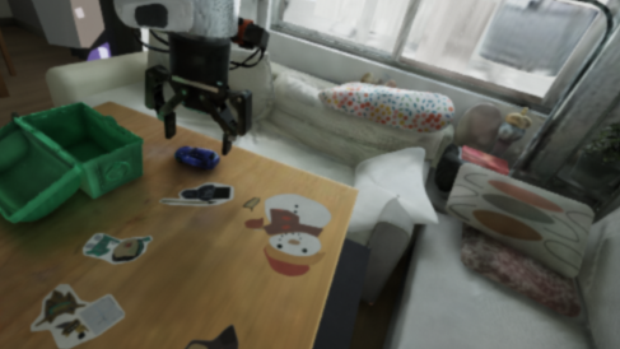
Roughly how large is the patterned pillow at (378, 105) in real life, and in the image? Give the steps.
True size ≈ 67.8 cm
Endpoints: (318, 97), (452, 116)
Size in the image = √((452 − 318)² + (116 − 97)²) = 135 px
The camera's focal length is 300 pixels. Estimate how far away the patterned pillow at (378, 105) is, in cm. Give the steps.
Depth = focal length × true size ÷ size in the image = 300 × 67.8 ÷ 135 = 150.7 cm
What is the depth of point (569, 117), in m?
1.514
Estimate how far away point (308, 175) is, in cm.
50.1
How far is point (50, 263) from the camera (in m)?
0.302
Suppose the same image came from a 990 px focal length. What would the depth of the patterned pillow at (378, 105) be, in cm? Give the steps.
Depth = focal length × true size ÷ size in the image = 990 × 67.8 ÷ 135 = 497.2 cm
